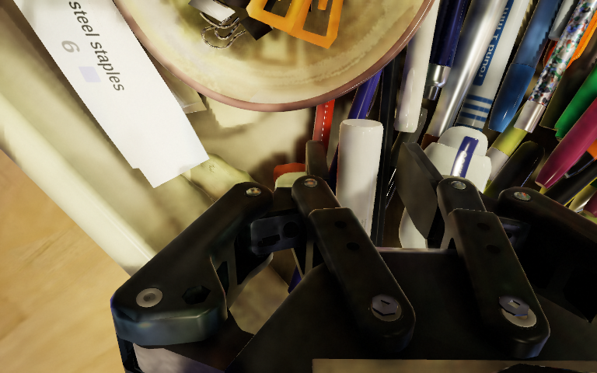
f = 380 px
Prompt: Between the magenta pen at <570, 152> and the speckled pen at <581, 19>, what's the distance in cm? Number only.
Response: 5.2

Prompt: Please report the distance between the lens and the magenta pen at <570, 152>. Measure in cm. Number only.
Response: 15.7

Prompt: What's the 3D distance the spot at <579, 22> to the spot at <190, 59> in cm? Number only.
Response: 15.3

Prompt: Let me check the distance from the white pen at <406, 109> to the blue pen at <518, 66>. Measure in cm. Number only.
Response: 5.5

